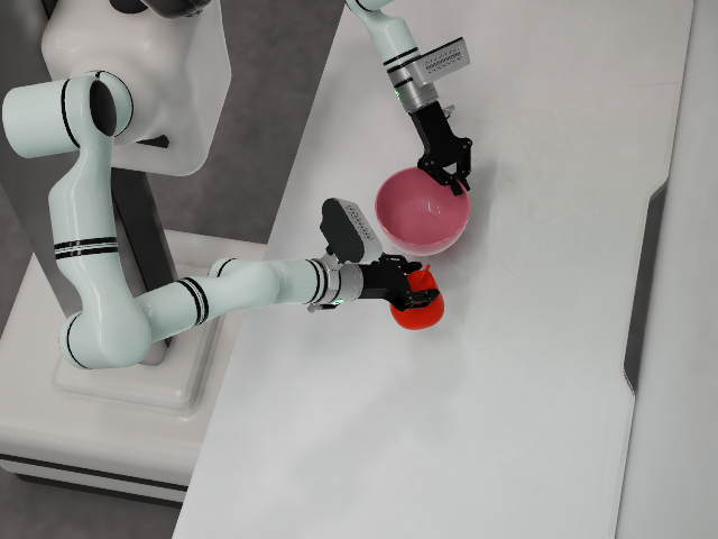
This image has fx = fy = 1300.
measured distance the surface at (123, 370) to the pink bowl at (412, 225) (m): 0.68
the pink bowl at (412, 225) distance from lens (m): 2.03
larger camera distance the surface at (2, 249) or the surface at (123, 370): surface at (2, 249)
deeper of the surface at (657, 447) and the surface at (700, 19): surface at (700, 19)
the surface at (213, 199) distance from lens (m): 3.01
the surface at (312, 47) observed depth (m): 3.23
